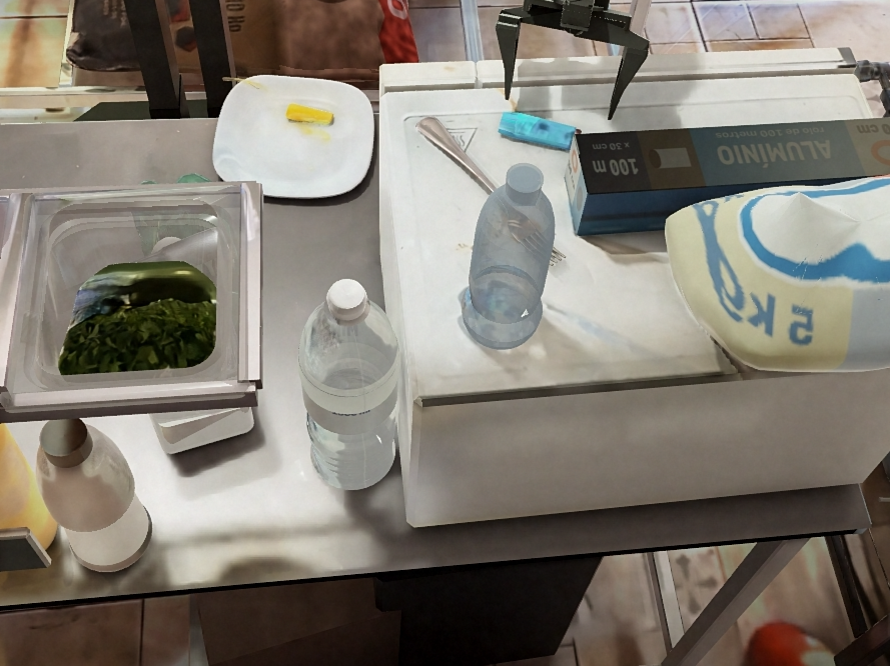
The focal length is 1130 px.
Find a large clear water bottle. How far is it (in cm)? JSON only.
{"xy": [326, 363], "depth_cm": 99.5}
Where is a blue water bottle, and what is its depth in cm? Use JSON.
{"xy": [506, 298], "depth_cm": 90.3}
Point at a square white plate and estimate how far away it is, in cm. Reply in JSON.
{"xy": [315, 165], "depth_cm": 143.9}
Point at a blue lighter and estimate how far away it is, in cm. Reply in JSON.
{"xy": [540, 135], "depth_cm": 110.3}
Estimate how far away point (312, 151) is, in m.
1.450
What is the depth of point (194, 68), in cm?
240.7
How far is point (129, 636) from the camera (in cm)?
199.1
